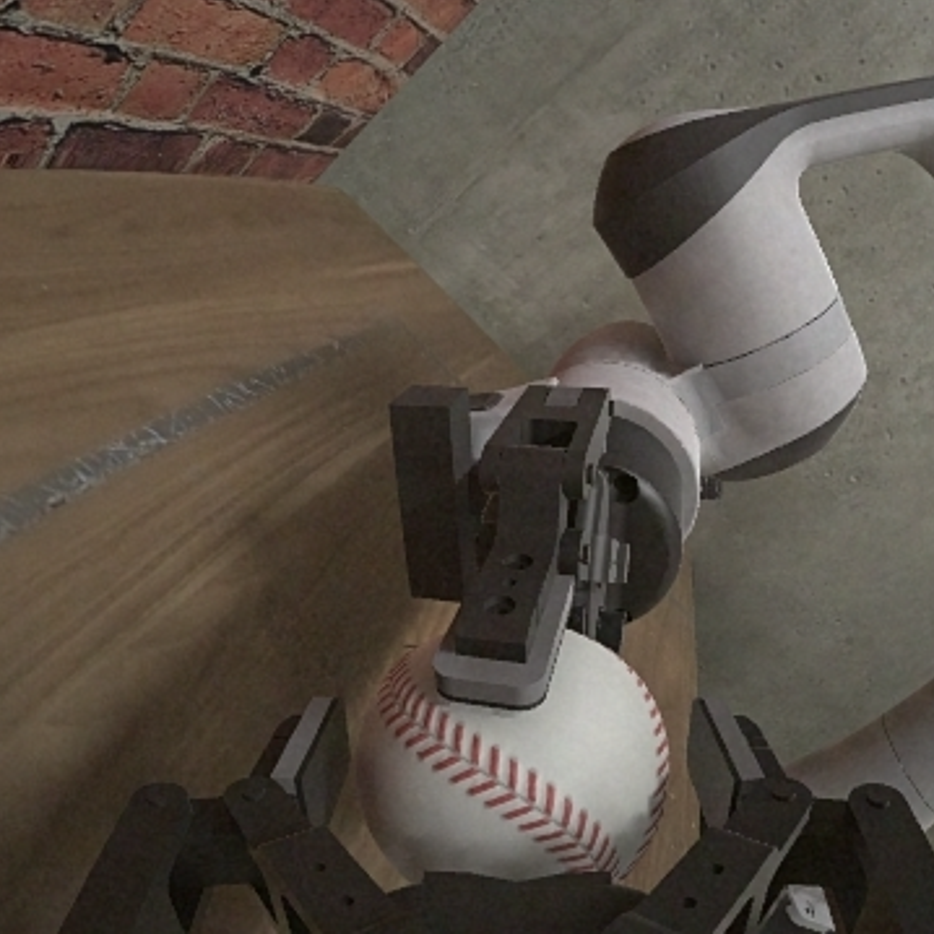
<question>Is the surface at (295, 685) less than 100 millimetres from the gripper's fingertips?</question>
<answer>No.</answer>
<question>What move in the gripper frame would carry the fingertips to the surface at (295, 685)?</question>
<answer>111 millimetres left, 74 millimetres down, 140 millimetres forward.</answer>
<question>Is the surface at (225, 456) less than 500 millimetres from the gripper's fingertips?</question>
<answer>Yes.</answer>
